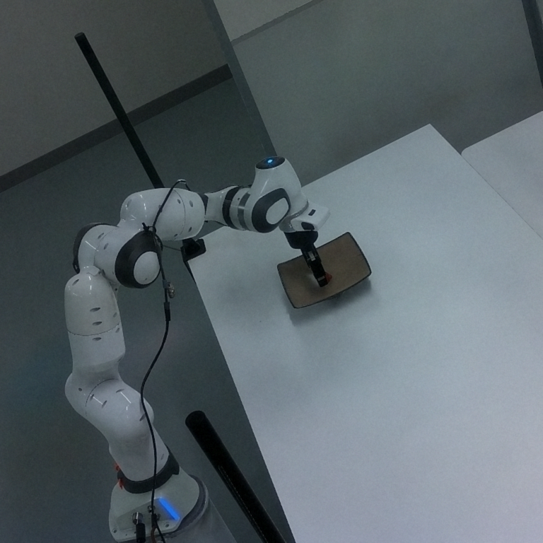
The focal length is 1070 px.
From the lens, the point at x=426, y=96 is about 3.56 meters away.
Relative to the camera, the point at x=428, y=418 sits at a depth of 2.20 meters.
The image puts the point at x=493, y=105 at a depth of 3.65 meters.
Relative to the camera, the point at x=258, y=469 sits at a depth of 3.37 meters.
The estimated depth of the point at x=81, y=406 from the camera is 2.25 meters.
